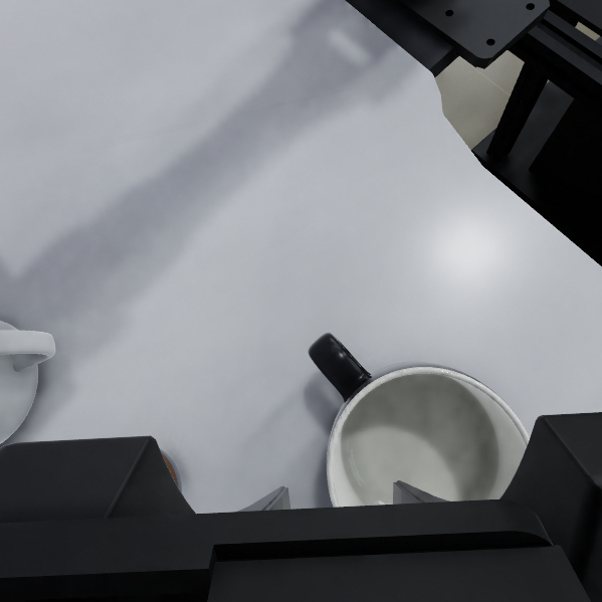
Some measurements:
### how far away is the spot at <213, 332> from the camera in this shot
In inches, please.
Depth: 11.7 inches.

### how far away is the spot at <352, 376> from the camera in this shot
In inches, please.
Depth: 7.9 inches.

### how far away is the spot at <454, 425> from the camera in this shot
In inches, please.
Depth: 9.9 inches.

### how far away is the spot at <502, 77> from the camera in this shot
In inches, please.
Depth: 42.3 inches.

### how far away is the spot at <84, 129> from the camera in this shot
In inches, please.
Depth: 13.8 inches.

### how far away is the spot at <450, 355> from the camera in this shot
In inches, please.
Depth: 10.4 inches.

